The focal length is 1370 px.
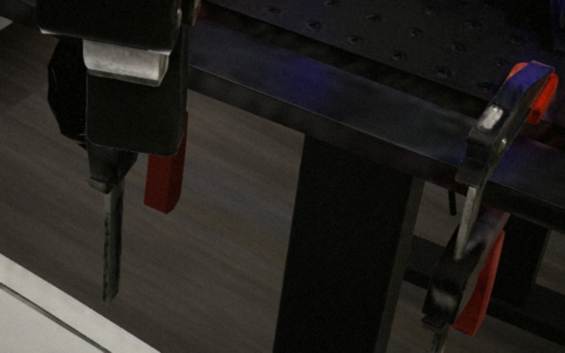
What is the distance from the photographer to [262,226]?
210.3cm

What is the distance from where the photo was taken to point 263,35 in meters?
0.761

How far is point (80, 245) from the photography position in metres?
2.030

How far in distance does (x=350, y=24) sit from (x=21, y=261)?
1.317 meters

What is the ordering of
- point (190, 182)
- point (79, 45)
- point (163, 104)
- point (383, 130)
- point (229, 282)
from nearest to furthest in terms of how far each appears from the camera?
point (163, 104)
point (383, 130)
point (79, 45)
point (229, 282)
point (190, 182)

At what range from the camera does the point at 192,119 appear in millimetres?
2272

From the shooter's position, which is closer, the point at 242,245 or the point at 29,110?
the point at 242,245

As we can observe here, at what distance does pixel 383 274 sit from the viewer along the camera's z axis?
88.3 cm

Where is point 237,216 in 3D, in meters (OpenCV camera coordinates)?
(-0.069, 0.062, 2.113)

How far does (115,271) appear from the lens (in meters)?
0.850

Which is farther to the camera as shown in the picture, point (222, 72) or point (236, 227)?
point (236, 227)

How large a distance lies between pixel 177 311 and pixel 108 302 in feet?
3.627

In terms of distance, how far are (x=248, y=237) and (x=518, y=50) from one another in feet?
4.413

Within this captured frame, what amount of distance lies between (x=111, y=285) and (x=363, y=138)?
22.1 centimetres

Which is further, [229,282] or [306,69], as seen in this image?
[229,282]

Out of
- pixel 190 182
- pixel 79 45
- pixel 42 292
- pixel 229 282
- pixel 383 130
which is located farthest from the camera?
pixel 190 182

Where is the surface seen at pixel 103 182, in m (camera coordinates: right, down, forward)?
(-0.101, 0.003, 0.772)

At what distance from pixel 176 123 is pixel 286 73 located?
43.6cm

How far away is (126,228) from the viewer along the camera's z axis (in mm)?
2068

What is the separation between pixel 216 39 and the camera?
2.490 feet

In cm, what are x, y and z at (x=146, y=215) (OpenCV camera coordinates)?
(-20.7, 6.0, 209.2)

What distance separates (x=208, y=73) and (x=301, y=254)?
0.208 meters

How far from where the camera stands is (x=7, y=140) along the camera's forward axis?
218.3 cm
